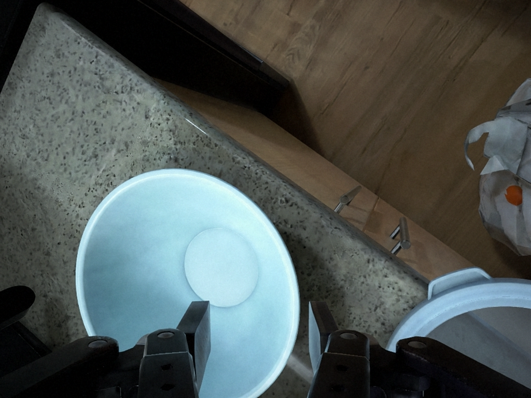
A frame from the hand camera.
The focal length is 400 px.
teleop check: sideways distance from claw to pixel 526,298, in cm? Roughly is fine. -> 19 centimetres to the right
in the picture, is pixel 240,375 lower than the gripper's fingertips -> Yes
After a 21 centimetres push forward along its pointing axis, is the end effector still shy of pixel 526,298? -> No
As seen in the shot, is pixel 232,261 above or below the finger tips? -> Above
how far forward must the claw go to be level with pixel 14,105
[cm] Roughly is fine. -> 27 centimetres
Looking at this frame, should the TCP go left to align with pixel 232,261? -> Yes
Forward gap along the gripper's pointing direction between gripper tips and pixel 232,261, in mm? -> 195 millimetres
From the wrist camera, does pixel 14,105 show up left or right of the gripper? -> Left
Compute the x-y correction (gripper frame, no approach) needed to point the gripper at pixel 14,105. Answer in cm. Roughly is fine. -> 27 centimetres to the left / 14 centimetres up
